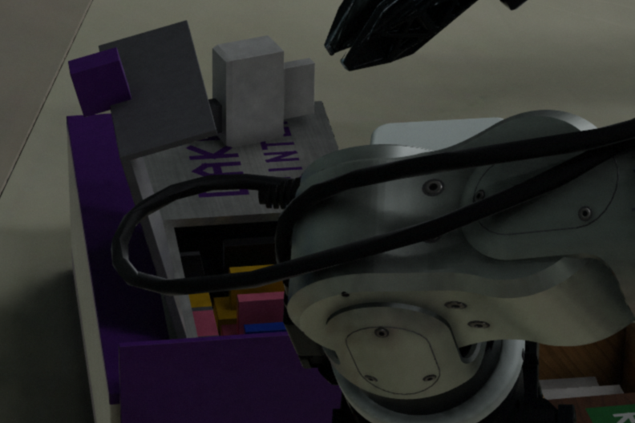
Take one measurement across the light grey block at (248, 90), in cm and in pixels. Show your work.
True size ≈ 4.8 cm
Edge pixels: (210, 98), (314, 79)
Size in the image = √((314 - 210)² + (98 - 79)²) = 106 px
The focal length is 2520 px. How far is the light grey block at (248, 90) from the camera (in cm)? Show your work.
Distance = focal length × true size / size in the image = 2520 × 4.8 / 106 = 114.1 cm
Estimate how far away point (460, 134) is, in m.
0.83
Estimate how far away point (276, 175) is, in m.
1.11
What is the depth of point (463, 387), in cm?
76.5
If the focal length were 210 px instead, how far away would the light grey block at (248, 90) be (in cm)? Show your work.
Distance = focal length × true size / size in the image = 210 × 4.8 / 106 = 9.5 cm
